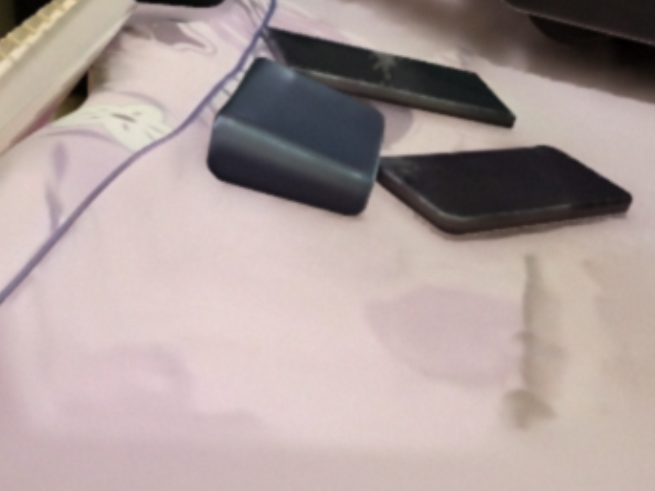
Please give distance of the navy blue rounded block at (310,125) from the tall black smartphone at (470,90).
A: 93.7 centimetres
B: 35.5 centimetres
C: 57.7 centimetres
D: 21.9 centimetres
D
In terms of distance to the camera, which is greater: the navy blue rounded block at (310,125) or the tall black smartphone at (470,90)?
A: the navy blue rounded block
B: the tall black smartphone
B
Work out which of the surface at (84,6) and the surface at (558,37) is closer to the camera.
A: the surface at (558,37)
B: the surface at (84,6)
B
